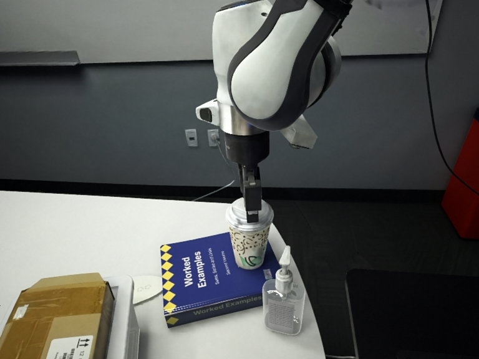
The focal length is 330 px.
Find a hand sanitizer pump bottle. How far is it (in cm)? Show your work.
Location: (279, 313)
Edge pixels: (262, 290), (304, 290)
Span in the image = 304 − 262 = 42 px
Real span ≈ 7.1 cm
Distance = focal length × real span / span in the image = 330 × 7.1 / 42 = 55.8 cm
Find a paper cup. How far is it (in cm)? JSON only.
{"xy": [250, 255], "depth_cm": 65.4}
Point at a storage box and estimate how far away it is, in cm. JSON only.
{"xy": [120, 310], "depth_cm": 52.7}
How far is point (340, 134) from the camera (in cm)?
186.1
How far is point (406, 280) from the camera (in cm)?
52.6
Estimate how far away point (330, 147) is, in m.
1.913
